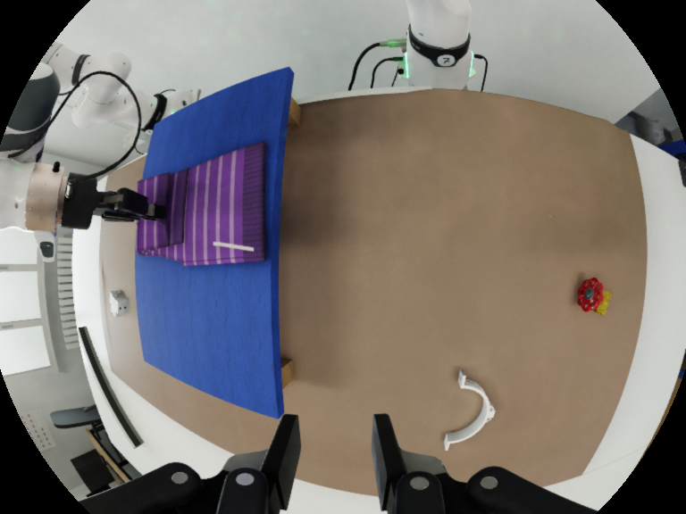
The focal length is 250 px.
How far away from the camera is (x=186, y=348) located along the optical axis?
348mm

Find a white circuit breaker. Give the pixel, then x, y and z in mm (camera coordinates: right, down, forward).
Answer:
[121,306], at (-673, 151, 535)

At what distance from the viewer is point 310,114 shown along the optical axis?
398 mm

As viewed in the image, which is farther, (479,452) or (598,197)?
(479,452)

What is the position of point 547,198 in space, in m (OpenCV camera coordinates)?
(0.324, -0.093, 0.294)

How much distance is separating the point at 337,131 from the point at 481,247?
0.297 metres

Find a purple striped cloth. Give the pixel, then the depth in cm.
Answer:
(224, 185), 31.4 cm

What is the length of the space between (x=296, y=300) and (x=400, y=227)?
0.202m

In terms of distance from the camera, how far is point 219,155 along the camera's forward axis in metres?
0.331

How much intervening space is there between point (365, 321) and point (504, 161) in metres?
0.335

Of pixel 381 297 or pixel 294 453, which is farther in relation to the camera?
pixel 381 297

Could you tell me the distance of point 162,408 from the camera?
1.724 ft

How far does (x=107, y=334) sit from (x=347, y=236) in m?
1.001

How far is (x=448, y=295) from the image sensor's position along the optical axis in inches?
13.29

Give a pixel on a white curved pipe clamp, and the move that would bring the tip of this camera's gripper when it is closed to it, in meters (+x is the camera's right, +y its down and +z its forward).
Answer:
(476,425), offset (0.224, 0.204, 0.216)

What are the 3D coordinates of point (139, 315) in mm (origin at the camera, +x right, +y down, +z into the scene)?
(-428, 123, 391)

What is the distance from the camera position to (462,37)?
0.277 m

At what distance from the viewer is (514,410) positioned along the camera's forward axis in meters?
0.298

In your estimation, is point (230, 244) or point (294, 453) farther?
point (230, 244)

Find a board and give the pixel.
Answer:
[213,302]

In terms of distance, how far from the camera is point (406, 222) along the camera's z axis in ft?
1.165
